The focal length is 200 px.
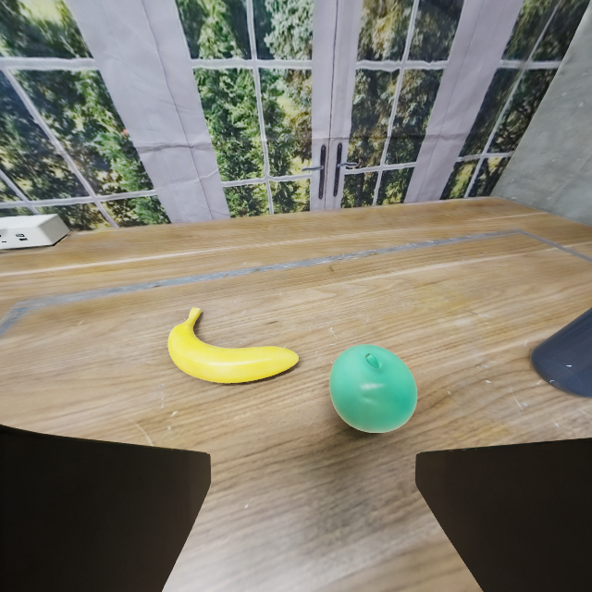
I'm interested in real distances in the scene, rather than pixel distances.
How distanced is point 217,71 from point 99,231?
17.42 inches

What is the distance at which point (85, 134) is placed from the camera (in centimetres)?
39.2

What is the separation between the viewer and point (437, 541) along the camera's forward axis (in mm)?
143

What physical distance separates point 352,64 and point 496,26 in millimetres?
357

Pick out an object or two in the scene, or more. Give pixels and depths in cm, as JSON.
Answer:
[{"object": "yellow toy banana", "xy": [281, 359], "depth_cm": 21.8}, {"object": "white box", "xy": [51, 234], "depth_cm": 43.9}, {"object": "green toy apple", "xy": [366, 403], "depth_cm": 14.6}]

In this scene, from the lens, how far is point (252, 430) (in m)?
0.19

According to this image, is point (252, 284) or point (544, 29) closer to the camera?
point (252, 284)

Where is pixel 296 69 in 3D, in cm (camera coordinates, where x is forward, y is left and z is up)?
(41.7, -0.1, 46.4)

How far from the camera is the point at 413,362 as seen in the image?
24.6 cm

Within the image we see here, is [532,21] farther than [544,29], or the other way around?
[544,29]

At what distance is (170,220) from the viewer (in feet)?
1.76

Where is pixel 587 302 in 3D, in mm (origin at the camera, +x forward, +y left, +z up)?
(327, -470, -11)

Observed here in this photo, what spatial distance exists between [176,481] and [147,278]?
39.5cm

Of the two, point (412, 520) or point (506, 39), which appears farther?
point (506, 39)

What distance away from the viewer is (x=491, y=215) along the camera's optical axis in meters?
0.60

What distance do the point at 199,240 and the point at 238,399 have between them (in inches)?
15.09

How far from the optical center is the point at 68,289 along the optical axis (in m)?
0.34

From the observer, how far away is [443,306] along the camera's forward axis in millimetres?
318
